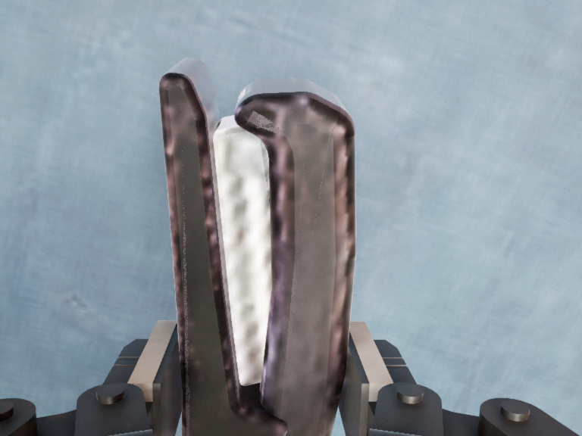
how much do we translate the arm in the plane perpendicular to the gripper's axis to target the spot at (10, 115)
I need it in m.

left: 0.079 m / up: 0.062 m

how much do we translate the arm in the plane perpendicular to the gripper's axis to target the spot at (7, 1)
I need it in m.

left: 0.075 m / up: 0.095 m

how much do we translate the arm in the plane perpendicular to the gripper's axis to target the spot at (92, 257)
I need it in m.

left: 0.060 m / up: 0.012 m

